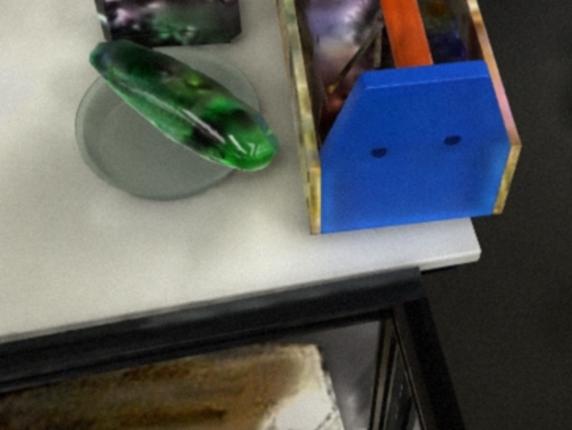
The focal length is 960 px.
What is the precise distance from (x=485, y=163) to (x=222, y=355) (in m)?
0.57

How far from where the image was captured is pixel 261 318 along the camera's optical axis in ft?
1.73

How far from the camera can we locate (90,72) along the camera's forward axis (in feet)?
2.08

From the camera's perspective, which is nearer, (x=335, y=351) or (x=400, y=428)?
(x=400, y=428)

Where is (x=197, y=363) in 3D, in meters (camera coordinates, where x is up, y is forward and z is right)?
(-0.158, 1.031, -0.093)

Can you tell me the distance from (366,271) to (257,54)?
178mm

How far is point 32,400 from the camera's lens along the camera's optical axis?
1.01 m

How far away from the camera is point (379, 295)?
0.54m

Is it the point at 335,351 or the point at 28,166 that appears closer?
the point at 28,166

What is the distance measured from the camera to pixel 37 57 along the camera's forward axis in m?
0.64

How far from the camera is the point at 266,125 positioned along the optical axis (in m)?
0.56

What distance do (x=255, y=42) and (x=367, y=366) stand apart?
1.595 ft

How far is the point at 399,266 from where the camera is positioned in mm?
552

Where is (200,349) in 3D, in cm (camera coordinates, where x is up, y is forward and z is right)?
(-7.4, 53.5, -4.7)

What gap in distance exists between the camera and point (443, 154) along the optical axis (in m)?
0.51

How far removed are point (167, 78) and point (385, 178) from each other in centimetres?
14.0
